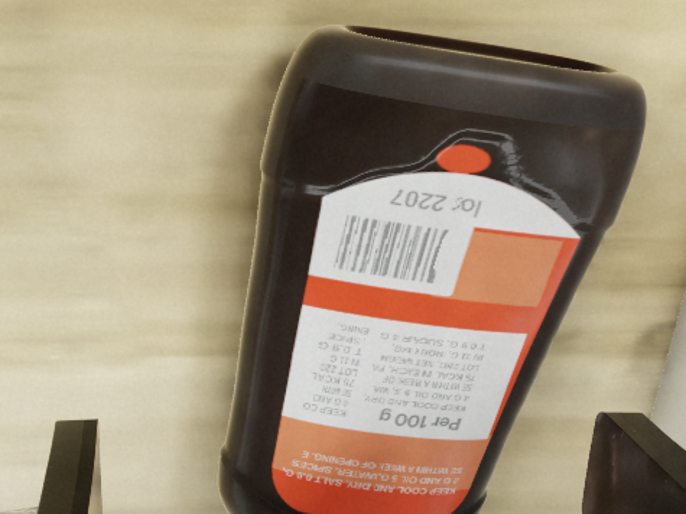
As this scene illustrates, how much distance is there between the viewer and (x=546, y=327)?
220 mm

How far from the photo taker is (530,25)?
22.2 centimetres

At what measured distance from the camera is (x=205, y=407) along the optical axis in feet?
0.793

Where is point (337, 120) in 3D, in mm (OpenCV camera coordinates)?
(-2, -27, 189)

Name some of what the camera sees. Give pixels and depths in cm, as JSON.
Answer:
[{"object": "dark bottle", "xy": [491, 207], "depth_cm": 20.2}]

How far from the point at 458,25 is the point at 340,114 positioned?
4.6cm

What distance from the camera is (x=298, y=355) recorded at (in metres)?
0.209

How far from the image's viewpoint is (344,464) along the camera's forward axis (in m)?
0.219

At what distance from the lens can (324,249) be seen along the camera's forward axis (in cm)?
20.0

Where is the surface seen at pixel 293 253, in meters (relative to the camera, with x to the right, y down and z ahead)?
(-0.011, -0.001, 0.200)

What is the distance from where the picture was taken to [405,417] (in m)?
0.218

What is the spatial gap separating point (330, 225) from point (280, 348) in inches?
1.25

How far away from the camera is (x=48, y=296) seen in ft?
0.724
